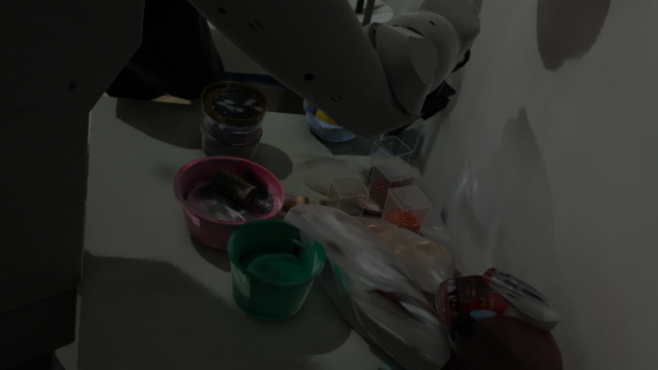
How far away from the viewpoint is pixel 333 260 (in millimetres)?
1164

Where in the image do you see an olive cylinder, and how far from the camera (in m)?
(228, 182), 1.247 m

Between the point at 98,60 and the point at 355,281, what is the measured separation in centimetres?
42.8

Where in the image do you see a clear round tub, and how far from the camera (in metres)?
(226, 134), 1.360 metres

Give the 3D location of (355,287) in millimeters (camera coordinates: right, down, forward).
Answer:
(34, 132, 1133)

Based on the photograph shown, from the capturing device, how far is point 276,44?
0.788 meters

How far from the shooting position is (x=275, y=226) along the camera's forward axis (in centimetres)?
118.6

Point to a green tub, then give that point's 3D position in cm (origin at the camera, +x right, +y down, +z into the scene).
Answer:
[257,265], at (-9.4, 10.6, 116.0)

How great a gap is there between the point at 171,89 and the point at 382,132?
61.4 centimetres

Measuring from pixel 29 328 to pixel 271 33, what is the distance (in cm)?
59.5

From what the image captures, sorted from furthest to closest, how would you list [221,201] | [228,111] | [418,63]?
[228,111], [221,201], [418,63]

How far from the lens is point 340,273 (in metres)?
1.147

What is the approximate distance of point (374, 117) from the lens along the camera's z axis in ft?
3.049

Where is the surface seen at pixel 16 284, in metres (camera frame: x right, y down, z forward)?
(-0.380, 0.121, 1.070)

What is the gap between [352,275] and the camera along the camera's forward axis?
114.7 cm

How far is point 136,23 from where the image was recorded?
958mm

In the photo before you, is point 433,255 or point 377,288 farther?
point 433,255

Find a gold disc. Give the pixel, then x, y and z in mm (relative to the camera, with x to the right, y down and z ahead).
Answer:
(238, 100), at (-144, -134, 1393)

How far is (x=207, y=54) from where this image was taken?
4.814ft

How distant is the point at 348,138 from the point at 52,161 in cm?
61.8

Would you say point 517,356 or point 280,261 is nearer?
point 517,356

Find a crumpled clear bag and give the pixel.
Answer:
(354, 267)
